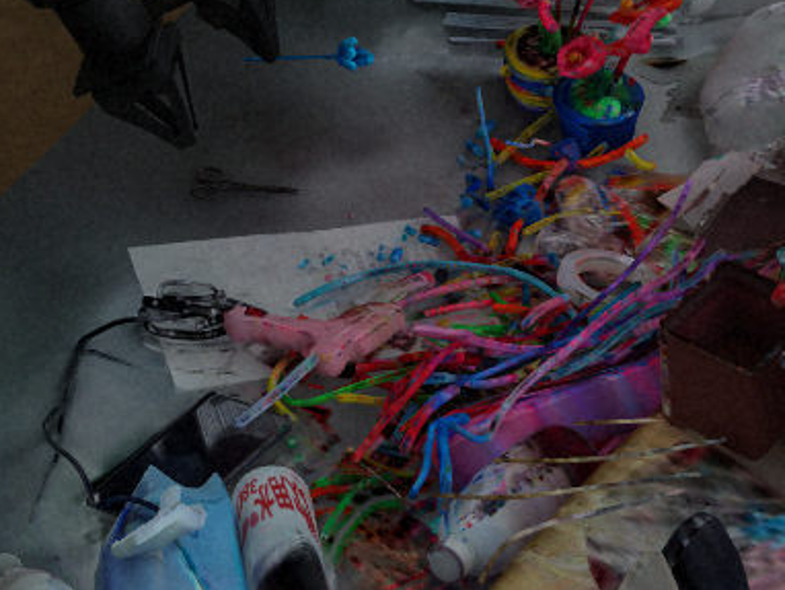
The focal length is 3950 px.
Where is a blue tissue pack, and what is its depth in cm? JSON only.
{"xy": [155, 564], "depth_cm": 263.3}
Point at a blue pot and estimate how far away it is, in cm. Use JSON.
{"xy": [594, 120], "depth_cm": 309.1}
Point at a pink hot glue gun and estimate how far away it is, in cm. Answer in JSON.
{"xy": [354, 327], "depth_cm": 288.7}
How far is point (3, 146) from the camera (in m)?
4.490
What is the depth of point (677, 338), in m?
2.617
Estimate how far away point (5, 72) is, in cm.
461.9
